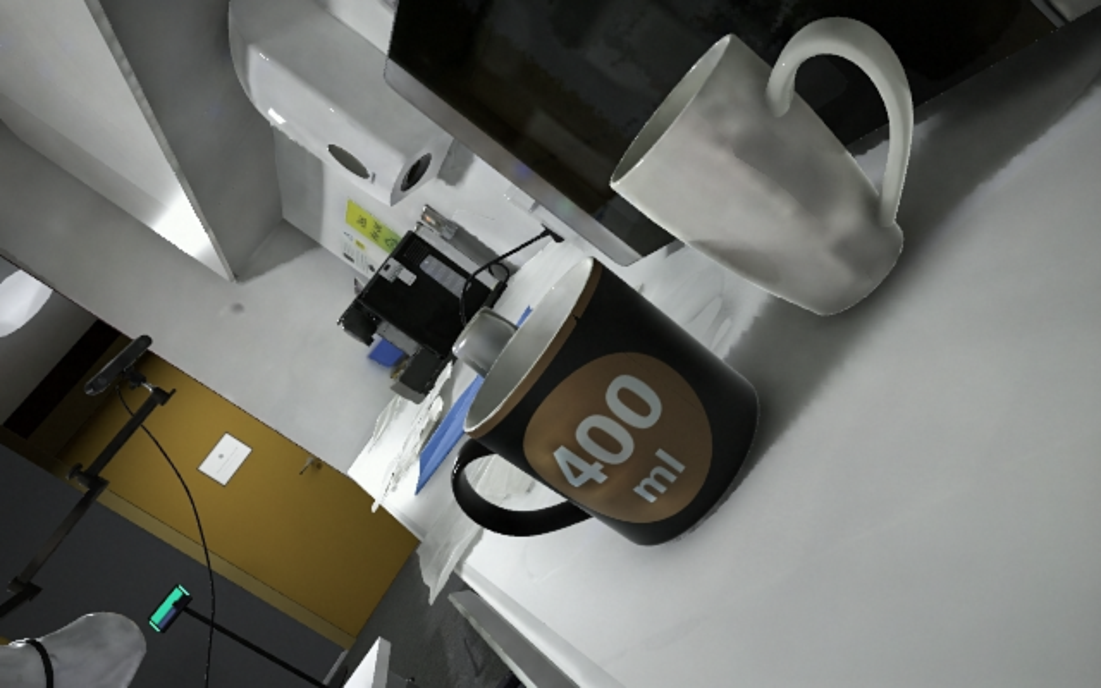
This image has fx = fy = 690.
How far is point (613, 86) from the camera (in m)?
0.383
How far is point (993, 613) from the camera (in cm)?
14.8
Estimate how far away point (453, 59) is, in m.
0.446
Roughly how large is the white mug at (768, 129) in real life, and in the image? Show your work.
Real span ≈ 10.2 cm
Edges: (686, 74), (895, 213)
Apparent span = sqrt((895 - 686)^2 + (213 - 74)^2) = 251 px
